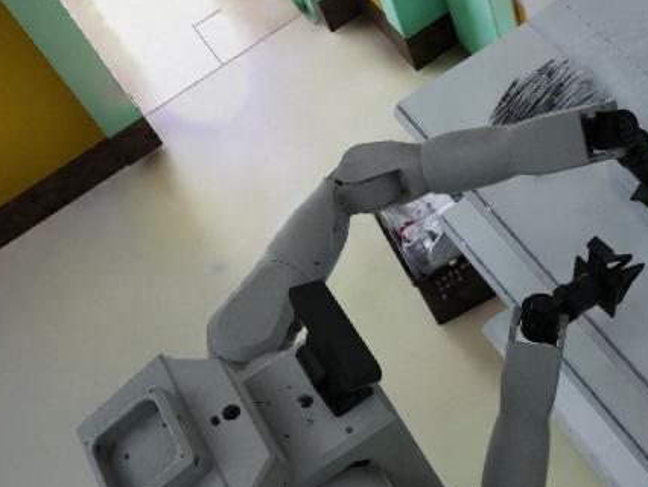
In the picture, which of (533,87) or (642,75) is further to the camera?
(533,87)

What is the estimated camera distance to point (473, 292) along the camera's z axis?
327.2cm

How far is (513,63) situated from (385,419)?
1183 mm

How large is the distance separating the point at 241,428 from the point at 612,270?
810 mm

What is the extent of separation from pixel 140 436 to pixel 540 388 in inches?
26.44

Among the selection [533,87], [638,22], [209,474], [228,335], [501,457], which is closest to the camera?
[209,474]

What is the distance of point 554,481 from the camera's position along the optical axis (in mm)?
2949

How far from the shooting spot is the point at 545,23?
227.4cm

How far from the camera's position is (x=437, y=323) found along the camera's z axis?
3.342 meters

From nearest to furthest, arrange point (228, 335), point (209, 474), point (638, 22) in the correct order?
1. point (209, 474)
2. point (228, 335)
3. point (638, 22)

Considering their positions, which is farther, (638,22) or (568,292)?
(638,22)

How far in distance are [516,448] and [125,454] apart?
0.653 meters

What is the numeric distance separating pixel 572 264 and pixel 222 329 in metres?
0.741

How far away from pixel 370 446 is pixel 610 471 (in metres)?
1.592

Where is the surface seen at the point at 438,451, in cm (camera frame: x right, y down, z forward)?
(33.9, 61.3, 311.3)

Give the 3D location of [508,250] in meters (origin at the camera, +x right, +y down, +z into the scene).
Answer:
(0.447, 0.016, 2.560)

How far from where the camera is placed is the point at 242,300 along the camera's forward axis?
1634 millimetres

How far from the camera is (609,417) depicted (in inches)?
88.74

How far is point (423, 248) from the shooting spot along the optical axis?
312.8 centimetres

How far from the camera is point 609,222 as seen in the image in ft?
6.614

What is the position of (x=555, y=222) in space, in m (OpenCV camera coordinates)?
(0.450, -0.040, 2.051)

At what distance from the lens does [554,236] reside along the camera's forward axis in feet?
6.674
